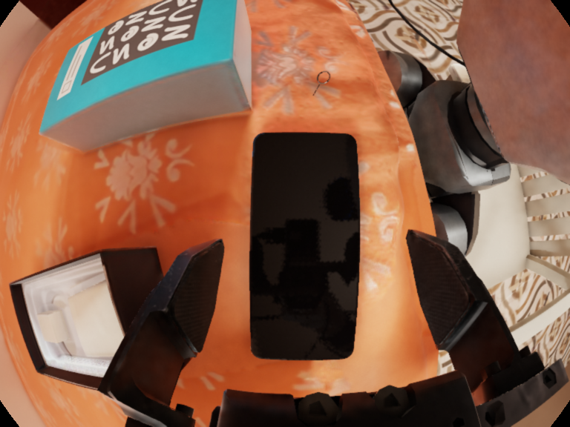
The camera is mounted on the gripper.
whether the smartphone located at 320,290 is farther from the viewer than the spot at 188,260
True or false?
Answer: True.
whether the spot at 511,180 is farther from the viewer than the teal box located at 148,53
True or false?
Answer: True.
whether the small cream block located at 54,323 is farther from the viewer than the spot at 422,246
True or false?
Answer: True.
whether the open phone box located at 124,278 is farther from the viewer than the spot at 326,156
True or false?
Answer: False.
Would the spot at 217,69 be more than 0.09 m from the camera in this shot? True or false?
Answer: True.
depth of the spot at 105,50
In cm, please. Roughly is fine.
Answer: It's roughly 11 cm from the lens.
